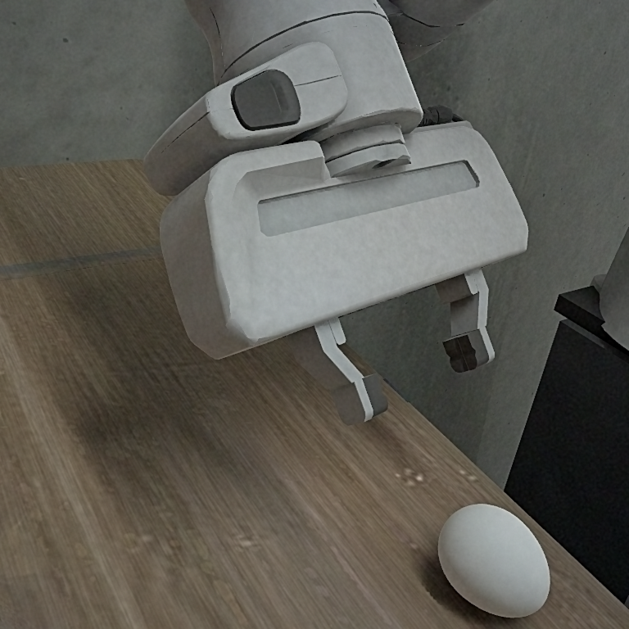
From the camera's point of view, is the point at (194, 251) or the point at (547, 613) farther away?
The farther one is the point at (547, 613).
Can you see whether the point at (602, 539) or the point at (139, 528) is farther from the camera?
The more distant is the point at (602, 539).
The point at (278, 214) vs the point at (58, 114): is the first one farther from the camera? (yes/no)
No.
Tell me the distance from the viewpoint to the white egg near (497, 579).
Approximately 33.2 cm.
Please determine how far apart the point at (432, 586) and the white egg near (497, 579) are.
They're about 4.3 cm apart.
